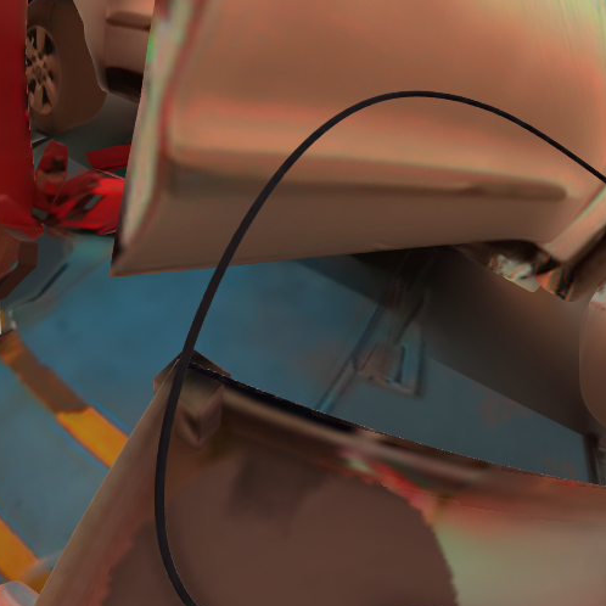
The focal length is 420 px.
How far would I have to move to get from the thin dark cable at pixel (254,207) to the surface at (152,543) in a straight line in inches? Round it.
6 inches
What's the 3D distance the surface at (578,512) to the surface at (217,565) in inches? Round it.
8 inches
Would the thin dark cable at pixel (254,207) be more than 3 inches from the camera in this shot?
yes
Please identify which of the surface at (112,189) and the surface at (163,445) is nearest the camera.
the surface at (163,445)
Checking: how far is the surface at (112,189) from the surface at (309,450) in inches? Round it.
56 inches
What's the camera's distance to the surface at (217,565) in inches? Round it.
6 inches
